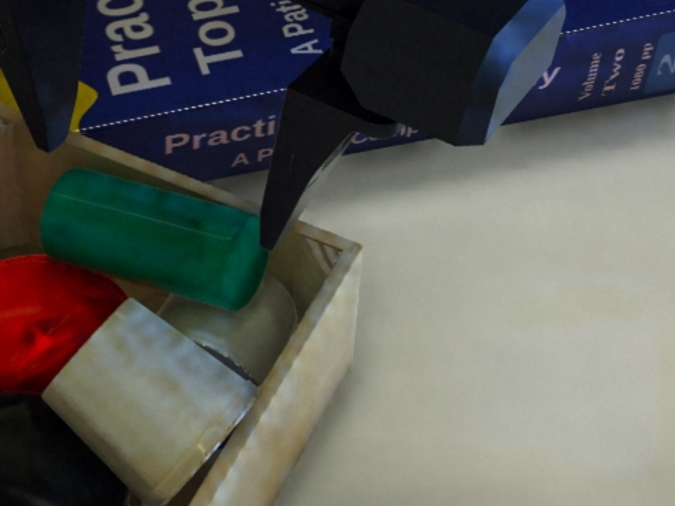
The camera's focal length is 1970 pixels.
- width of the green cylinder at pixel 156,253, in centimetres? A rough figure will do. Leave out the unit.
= 3
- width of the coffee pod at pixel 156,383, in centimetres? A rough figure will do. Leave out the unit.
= 4
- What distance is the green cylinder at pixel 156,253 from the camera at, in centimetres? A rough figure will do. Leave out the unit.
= 56
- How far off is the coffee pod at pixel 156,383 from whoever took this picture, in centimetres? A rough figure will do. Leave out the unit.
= 53
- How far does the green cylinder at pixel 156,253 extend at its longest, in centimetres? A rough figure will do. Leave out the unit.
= 7
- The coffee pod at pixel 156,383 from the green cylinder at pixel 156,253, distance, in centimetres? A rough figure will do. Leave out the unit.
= 5
